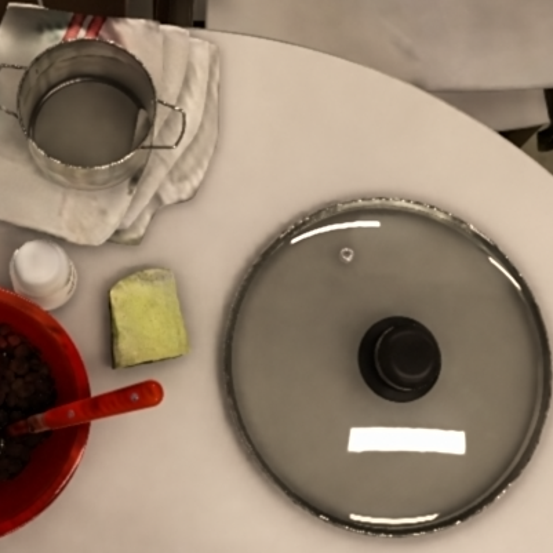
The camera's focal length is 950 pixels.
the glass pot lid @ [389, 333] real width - 24.4cm
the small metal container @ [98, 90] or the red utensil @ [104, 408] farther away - the small metal container
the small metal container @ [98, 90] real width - 9.7cm
